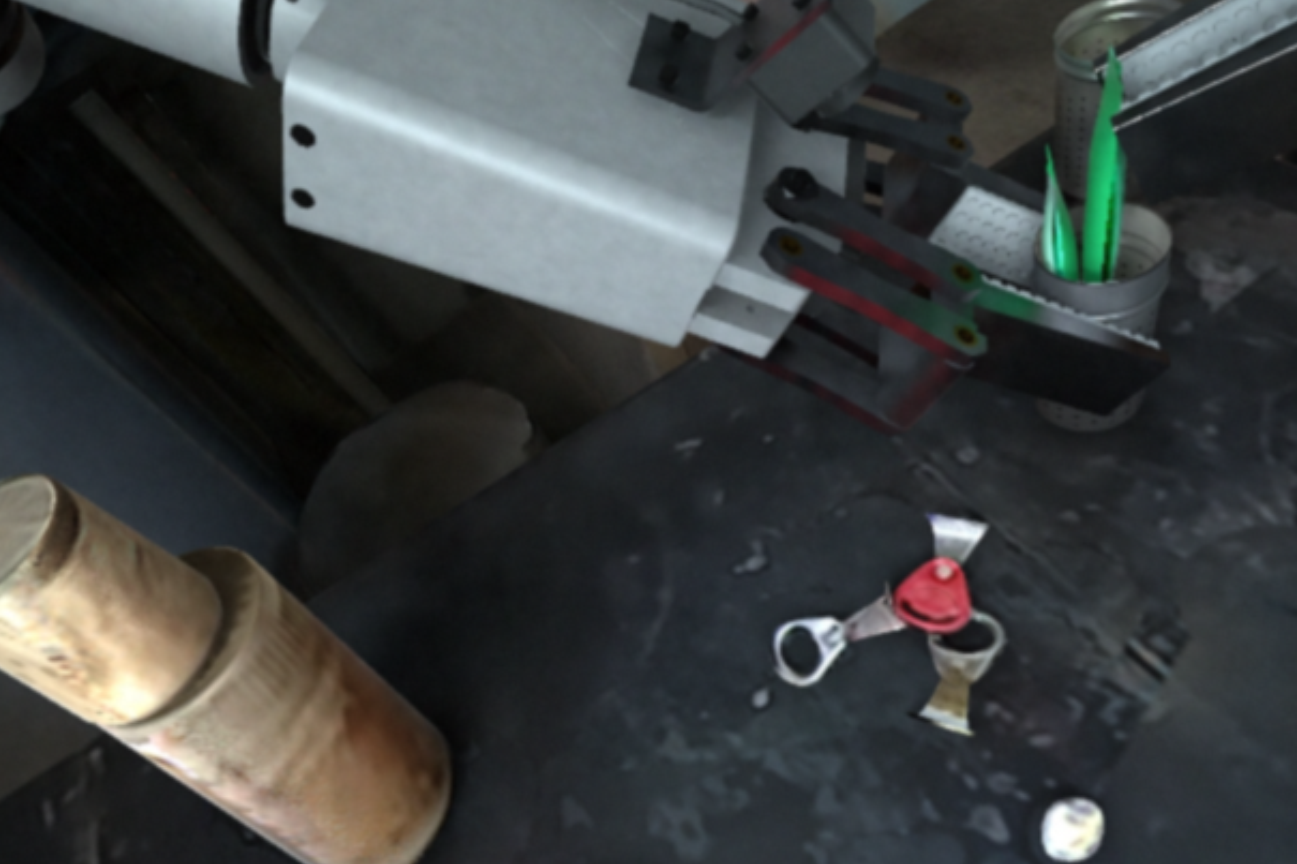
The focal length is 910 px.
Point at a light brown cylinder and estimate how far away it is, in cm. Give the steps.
Position in the image: (142, 639)
Edges: (19, 679), (115, 519)
Apparent size = √((115 − 19)² + (679 − 519)²) = 187 px
True size ≈ 3.3 cm
Distance = focal length × true size / apparent size = 910 × 3.3 / 187 = 16.1 cm
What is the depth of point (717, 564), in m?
0.280
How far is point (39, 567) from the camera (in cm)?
15.8
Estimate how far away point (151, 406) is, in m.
1.207
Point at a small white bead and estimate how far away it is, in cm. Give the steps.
Position in the image: (1066, 828)
Edges: (1072, 797), (1072, 861)
Apparent size = 861 − 797 = 64 px
True size ≈ 1.4 cm
Distance = focal length × true size / apparent size = 910 × 1.4 / 64 = 19.9 cm
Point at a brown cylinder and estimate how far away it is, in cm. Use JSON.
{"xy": [307, 749], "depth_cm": 20.9}
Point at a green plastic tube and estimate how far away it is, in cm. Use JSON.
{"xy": [1100, 179], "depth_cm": 21.0}
